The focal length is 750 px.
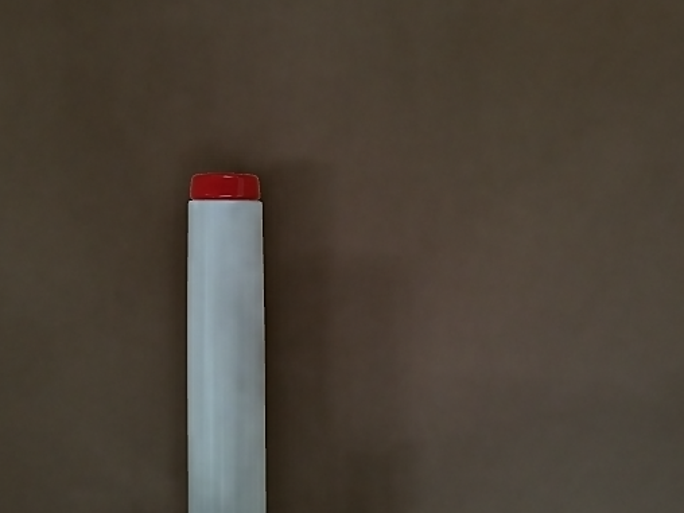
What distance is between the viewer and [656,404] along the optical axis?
6.30 inches

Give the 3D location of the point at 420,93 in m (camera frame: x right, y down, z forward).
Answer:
(0.016, -0.033, 0.154)

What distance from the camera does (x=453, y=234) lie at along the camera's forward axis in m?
0.156

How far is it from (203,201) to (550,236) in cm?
7.2

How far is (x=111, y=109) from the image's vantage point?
0.151 metres

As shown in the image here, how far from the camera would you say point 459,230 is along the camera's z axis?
0.156 m

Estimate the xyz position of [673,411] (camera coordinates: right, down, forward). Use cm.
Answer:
(7.1, 3.3, 16.0)

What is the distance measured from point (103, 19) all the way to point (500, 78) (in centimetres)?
8.1

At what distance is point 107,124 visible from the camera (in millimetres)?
151

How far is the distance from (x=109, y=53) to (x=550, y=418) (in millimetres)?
118

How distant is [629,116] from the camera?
15.6 cm

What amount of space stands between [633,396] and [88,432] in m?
0.115

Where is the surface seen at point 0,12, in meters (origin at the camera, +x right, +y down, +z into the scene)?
(-0.068, -0.049, 0.149)

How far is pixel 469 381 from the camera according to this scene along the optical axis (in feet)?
0.518

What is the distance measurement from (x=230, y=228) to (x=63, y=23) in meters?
0.055

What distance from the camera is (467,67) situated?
154 millimetres

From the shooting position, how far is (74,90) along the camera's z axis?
0.494 feet

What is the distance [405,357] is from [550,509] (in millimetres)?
46
